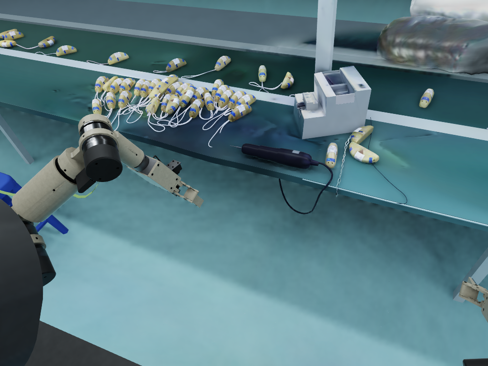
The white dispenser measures 21.9 centimetres across.
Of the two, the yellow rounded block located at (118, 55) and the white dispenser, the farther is the yellow rounded block.
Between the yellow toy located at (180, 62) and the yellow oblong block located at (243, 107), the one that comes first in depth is the yellow oblong block.
